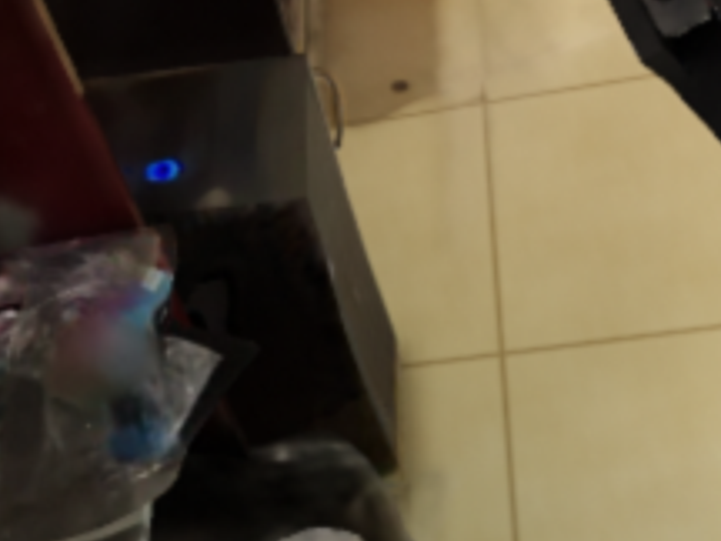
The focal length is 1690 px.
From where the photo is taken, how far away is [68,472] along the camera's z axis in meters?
1.123

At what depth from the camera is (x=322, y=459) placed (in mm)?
1530

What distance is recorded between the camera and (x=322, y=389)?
1.588m

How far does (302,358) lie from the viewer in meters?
1.556

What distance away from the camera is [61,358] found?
3.740 ft

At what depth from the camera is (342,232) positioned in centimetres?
157.7

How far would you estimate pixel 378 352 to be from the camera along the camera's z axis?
1.682m

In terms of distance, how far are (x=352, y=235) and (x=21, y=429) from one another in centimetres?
56.3

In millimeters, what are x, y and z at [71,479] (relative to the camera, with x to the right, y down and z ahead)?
(-194, 140, 1123)

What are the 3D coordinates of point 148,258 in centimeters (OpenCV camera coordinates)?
(-15.8, -0.9, 125.5)

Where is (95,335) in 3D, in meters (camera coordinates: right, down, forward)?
(-0.181, 0.044, 1.142)

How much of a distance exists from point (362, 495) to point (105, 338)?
45.7 centimetres

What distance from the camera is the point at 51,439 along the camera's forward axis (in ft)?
3.708

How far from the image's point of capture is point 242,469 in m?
1.516
